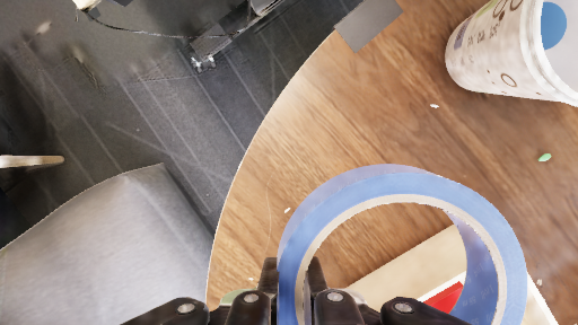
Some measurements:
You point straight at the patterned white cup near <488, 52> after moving 12 centimeters right and 11 centimeters up.
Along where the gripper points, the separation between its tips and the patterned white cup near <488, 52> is 6 centimeters.
